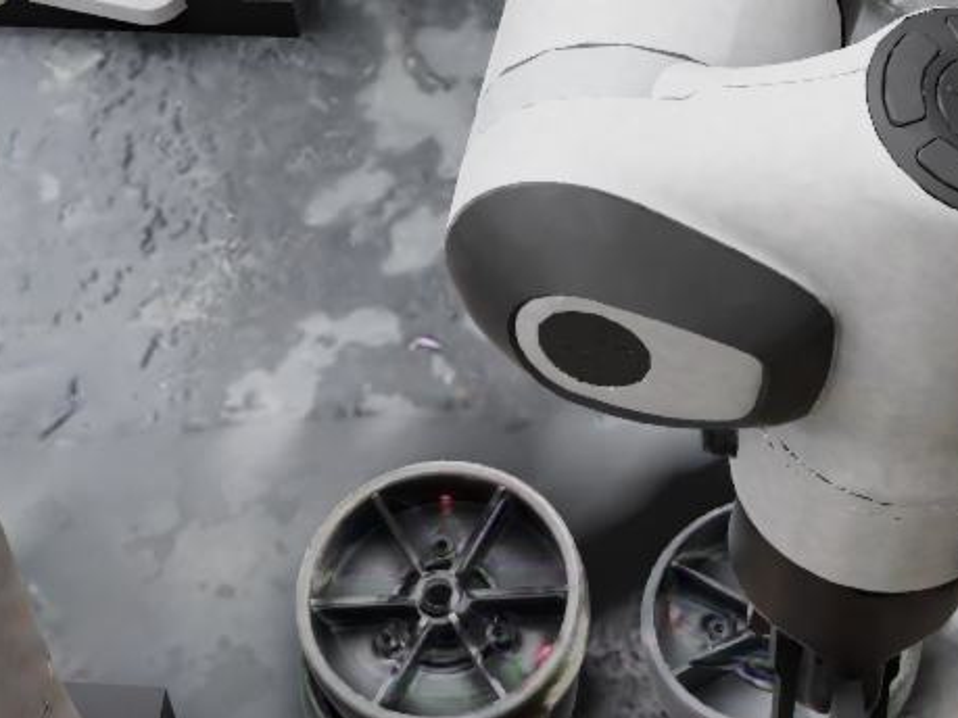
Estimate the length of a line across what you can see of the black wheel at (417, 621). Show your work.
True span ≈ 11.0 cm
Edges: (313, 674), (575, 543)
Apparent span = √((575 − 313)² + (674 − 543)²) = 293 px
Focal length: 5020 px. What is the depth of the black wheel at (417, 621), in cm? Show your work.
Distance from the camera = focal length × true span ÷ apparent span = 5020 × 11.0 ÷ 293 = 188.5 cm
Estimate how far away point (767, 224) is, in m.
1.34
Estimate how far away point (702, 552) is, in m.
1.95
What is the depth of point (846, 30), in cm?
143.0
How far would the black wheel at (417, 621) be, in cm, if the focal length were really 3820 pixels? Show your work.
Distance from the camera = focal length × true span ÷ apparent span = 3820 × 11.0 ÷ 293 = 143.4 cm
